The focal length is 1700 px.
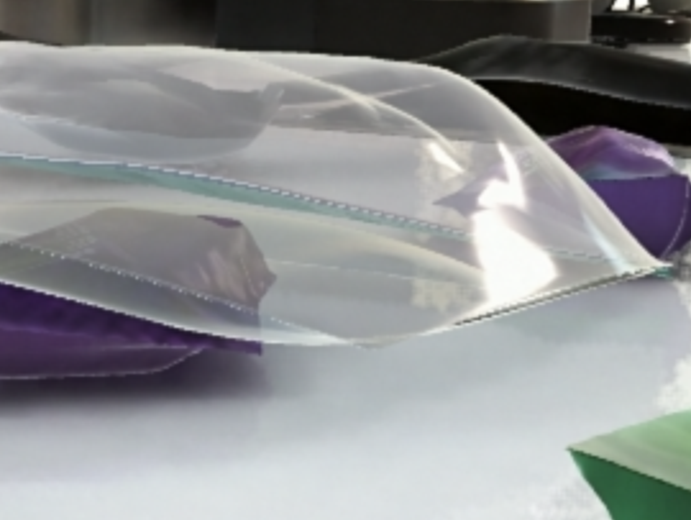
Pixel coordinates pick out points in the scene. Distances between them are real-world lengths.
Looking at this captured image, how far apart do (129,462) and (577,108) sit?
0.629 m

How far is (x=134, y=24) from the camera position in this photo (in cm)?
76.8

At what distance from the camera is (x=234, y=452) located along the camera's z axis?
0.700 ft

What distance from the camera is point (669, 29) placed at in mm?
1157

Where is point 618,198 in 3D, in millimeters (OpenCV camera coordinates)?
(53, -12, 336)

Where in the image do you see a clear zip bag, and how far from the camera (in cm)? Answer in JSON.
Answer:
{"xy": [203, 167], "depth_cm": 22.4}

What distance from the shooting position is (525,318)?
0.298 metres

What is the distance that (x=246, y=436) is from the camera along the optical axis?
0.220 m

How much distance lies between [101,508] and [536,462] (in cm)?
5.7

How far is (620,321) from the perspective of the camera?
29.9 centimetres

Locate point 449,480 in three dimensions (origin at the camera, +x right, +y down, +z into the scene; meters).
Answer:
(0.012, 0.026, 0.207)

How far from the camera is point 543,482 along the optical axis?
0.680 feet

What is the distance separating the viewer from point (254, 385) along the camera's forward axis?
246mm
